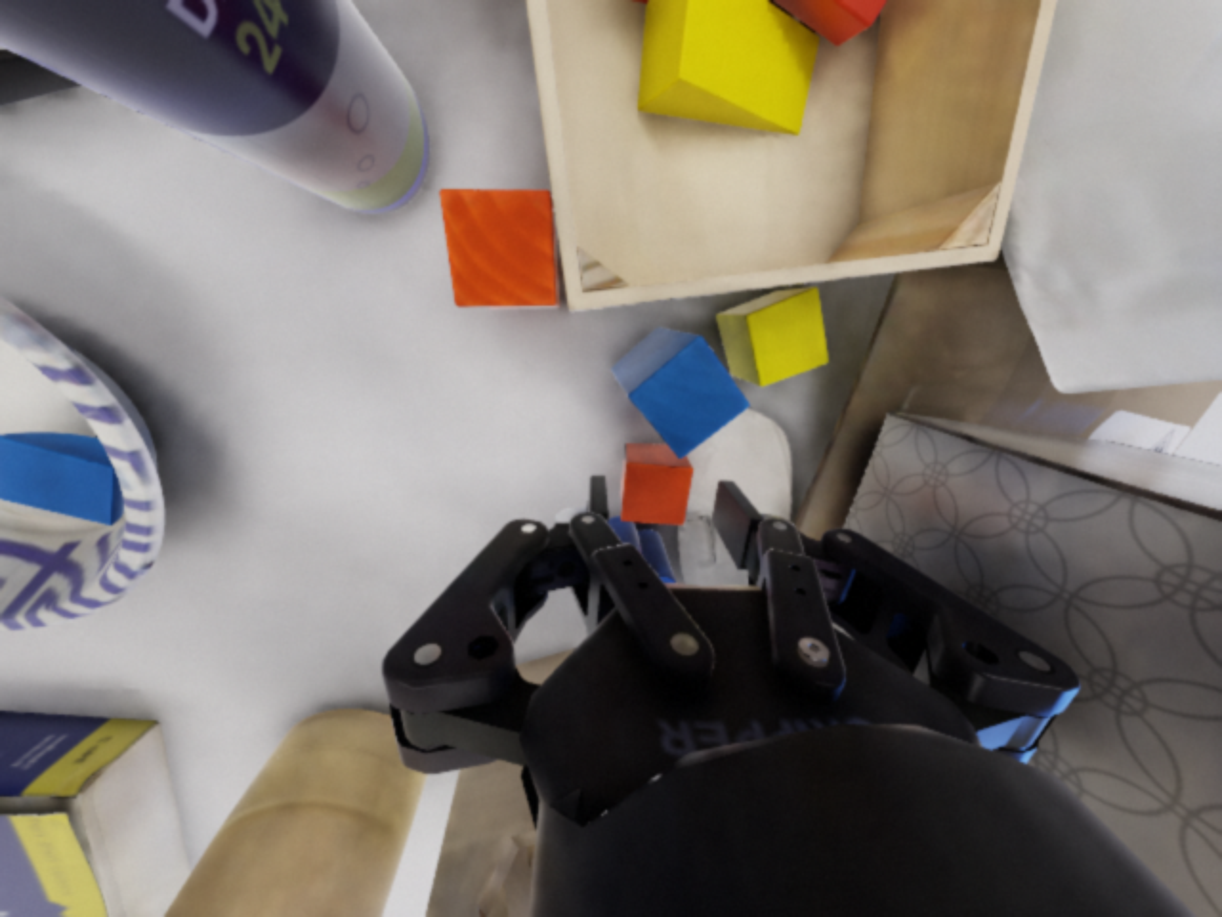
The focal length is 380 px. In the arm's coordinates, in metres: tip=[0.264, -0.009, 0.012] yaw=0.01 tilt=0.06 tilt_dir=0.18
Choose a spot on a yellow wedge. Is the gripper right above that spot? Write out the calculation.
Yellow wedge: pixel (743, 48)
Spot straight below the gripper: (648, 470)
Gap right in the picture: about 0.013 m
Gap up in the picture: about 0.160 m
Picture right, in the arm's axes = (cos(yaw), sin(yaw)) = (cos(0.01), sin(0.01)) = (1.000, 0.010)
Picture up, in the arm's axes = (-sin(yaw), cos(yaw)) = (-0.010, 1.000)
Move = gap right * picture right + gap up * picture up = 0.013 * (1.000, 0.010) + 0.160 * (-0.010, 1.000) = (0.011, 0.160) m
Target = tip + move = (0.264, -0.009) + (0.011, 0.160) = (0.275, 0.151) m
Distance to move = sqrt(0.011^2 + 0.160^2) = 0.160 m
Lined up (within 0.02 m)? 0.160 >= 0.02, so no
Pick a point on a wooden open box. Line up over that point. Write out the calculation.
Wooden open box: pixel (716, 209)
Spot straight below the gripper: (648, 470)
Gap right in the picture: about 0.016 m
Gap up in the picture: about 0.118 m
Picture right, in the arm's axes = (cos(yaw), sin(yaw)) = (cos(0.01), sin(0.01)) = (1.000, 0.010)
Picture up, in the arm's axes = (-sin(yaw), cos(yaw)) = (-0.010, 1.000)
Move = gap right * picture right + gap up * picture up = 0.016 * (1.000, 0.010) + 0.118 * (-0.010, 1.000) = (0.015, 0.118) m
Target = tip + move = (0.264, -0.009) + (0.015, 0.118) = (0.279, 0.109) m
Distance to move = sqrt(0.015^2 + 0.118^2) = 0.119 m
Lined up to begin with (within 0.02 m)? 0.119 >= 0.02, so no
